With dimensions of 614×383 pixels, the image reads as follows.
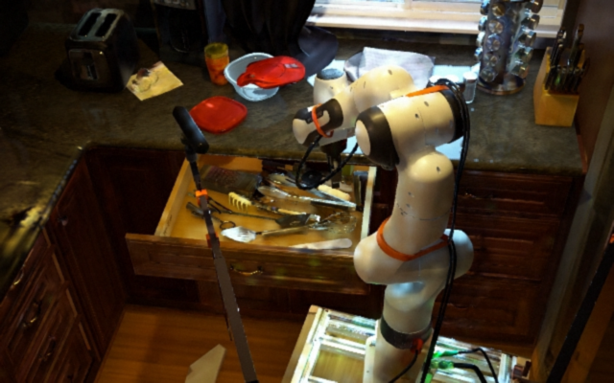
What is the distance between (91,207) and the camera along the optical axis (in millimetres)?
2471

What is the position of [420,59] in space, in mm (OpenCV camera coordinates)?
(378, -438, 2497)

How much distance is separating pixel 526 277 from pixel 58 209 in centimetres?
149.4

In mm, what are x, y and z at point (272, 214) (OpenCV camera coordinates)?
(-102, 67, 2247)

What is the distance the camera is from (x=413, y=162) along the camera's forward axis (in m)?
1.38

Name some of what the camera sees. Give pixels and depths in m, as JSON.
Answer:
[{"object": "flat beige scrap", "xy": [208, 362], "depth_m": 2.767}, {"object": "wooden knife block", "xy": [562, 99], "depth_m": 2.195}, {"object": "corner cabinet door", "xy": [97, 269], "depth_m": 2.555}, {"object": "red lid", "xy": [222, 113], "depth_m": 2.342}]

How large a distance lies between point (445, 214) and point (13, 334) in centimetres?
131.4

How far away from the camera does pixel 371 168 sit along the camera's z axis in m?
2.29

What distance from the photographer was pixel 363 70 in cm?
245.0

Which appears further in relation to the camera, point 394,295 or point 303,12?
point 303,12

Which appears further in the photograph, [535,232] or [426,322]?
[535,232]

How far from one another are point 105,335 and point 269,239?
0.88 metres

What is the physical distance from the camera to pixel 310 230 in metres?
2.19

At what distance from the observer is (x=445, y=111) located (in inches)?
54.46

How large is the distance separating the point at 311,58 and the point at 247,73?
0.29 m

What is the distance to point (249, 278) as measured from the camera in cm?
208.3

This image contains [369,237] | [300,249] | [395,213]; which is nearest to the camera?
[395,213]

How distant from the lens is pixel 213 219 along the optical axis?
223.4 cm
